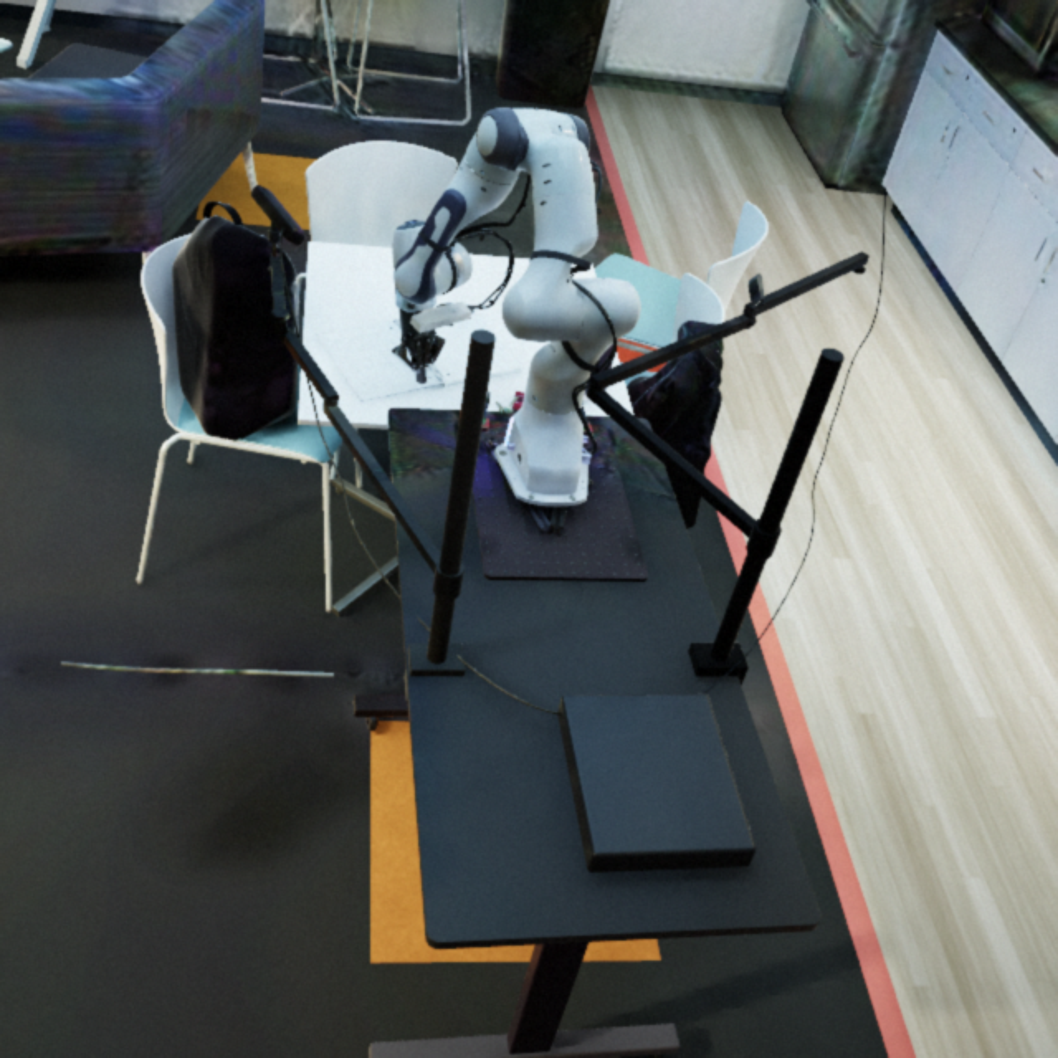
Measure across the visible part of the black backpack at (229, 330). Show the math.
Real size ≈ 52.8 cm
Edges: (204, 208), (251, 434)
Size in pixels = √((251 − 204)² + (434 − 208)²) = 231 px
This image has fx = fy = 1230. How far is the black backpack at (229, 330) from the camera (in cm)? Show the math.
Depth = focal length × real size / size in pixels = 1230 × 52.8 / 231 = 281.1 cm
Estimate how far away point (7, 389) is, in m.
3.71
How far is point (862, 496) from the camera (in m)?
3.96
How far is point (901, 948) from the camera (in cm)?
272.0
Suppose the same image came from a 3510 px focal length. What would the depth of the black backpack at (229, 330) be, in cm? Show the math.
Depth = focal length × real size / size in pixels = 3510 × 52.8 / 231 = 802.3 cm
